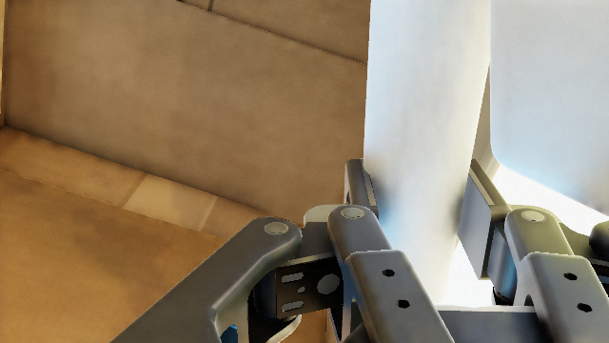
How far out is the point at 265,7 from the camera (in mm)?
450

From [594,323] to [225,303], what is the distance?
0.064 m

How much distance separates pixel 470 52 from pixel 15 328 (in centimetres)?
32.3

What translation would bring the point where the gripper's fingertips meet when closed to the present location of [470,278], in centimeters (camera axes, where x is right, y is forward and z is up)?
(14.0, 37.9, -10.8)

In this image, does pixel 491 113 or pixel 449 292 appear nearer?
pixel 491 113

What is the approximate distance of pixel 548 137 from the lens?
105 millimetres

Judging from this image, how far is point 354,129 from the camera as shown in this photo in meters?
0.484

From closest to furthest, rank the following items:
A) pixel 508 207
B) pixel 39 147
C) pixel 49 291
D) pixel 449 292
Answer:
pixel 508 207
pixel 49 291
pixel 39 147
pixel 449 292

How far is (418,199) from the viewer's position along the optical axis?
148 mm

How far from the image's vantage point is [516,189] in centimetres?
50.2

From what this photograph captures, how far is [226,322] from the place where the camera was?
0.334 feet

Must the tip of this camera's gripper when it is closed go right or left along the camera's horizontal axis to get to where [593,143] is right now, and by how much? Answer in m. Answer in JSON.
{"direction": "right", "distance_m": 0.020}

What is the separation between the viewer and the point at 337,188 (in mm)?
512

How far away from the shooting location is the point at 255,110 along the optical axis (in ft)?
1.598

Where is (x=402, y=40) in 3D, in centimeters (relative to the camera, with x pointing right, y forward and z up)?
(2.4, 13.0, 3.2)

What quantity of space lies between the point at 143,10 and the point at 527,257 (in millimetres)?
428

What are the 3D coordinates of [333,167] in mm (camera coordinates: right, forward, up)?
(28, 503, 4)

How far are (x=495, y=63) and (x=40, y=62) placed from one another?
483 mm

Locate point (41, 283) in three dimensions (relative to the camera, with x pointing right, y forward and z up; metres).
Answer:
(-0.182, 0.364, -0.077)

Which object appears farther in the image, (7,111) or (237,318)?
(7,111)

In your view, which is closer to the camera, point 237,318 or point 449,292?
point 237,318

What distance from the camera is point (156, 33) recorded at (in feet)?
1.530

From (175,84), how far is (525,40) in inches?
16.47

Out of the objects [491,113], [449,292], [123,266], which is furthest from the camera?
[449,292]

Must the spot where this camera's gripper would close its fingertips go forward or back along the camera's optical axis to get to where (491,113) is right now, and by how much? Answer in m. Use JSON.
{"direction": "back", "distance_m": 0.057}

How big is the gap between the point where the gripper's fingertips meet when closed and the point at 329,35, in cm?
30.6

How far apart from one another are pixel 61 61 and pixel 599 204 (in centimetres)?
49.1
